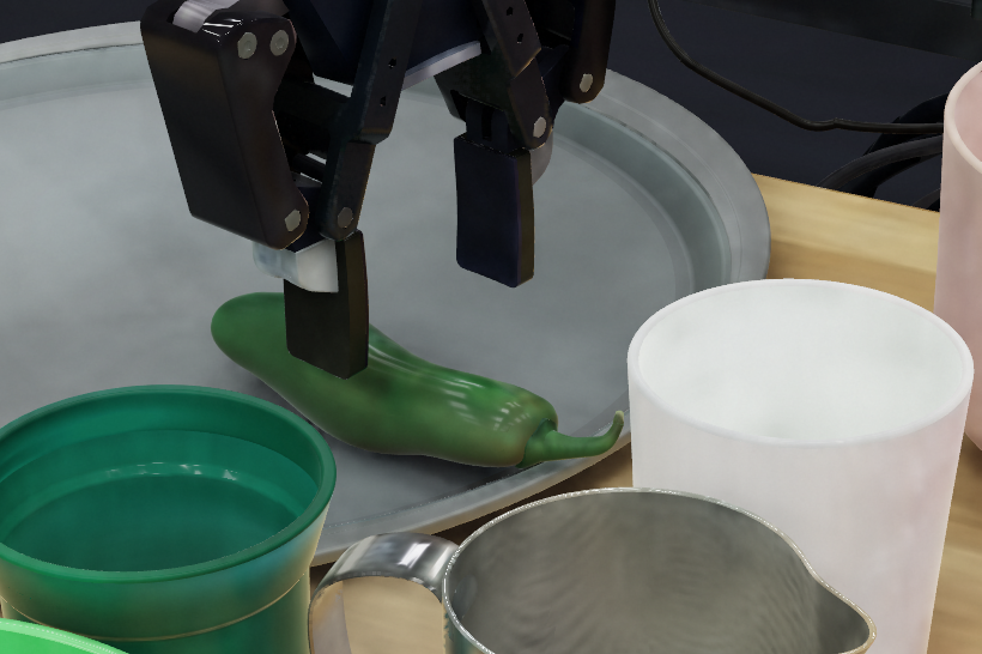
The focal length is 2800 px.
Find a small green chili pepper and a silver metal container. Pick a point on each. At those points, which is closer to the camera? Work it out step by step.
Small green chili pepper: pixel (438, 406), depth ≈ 68.9 cm
Silver metal container: pixel (685, 611), depth ≈ 55.5 cm
Depths: 55.5 < 68.9
Answer: silver metal container
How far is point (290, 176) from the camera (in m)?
0.635
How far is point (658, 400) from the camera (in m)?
0.576
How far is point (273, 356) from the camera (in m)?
0.730
